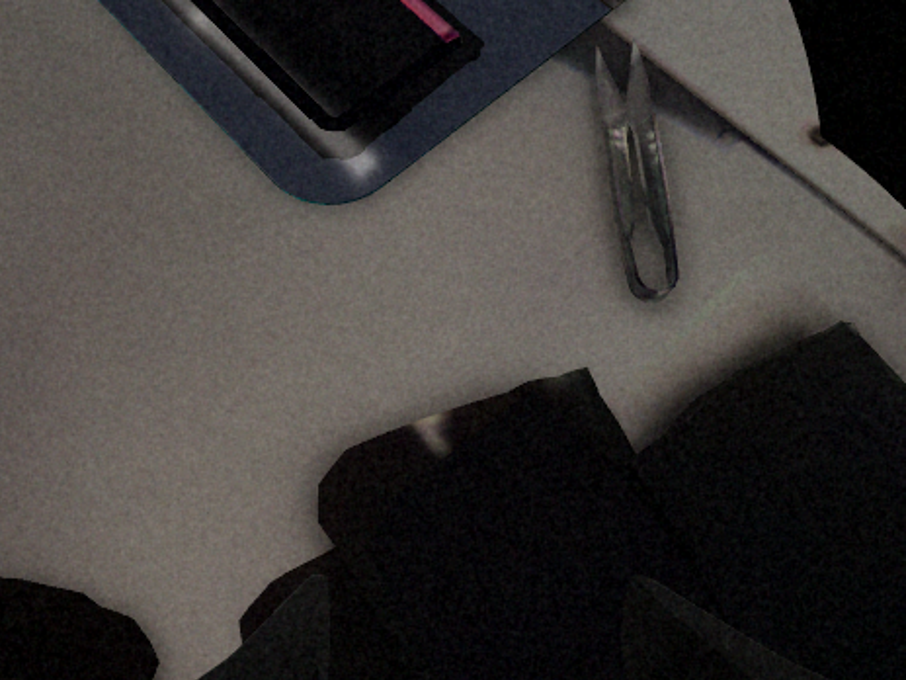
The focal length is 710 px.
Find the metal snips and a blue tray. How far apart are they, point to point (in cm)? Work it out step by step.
Metal snips: at (647, 139), depth ≈ 26.4 cm
Blue tray: at (311, 165), depth ≈ 26.6 cm
Gap in the image plane ≈ 12.5 cm
Depth gap = 26.6 − 26.4 = 0.2 cm
Distance = √(gap in the image plane² + depth gap²) = √(12.5² + 0.2²) = 12.5 cm
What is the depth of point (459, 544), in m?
0.21
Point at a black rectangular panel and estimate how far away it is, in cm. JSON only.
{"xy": [432, 57], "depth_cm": 28.1}
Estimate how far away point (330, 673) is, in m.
0.21
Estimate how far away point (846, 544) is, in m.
0.22
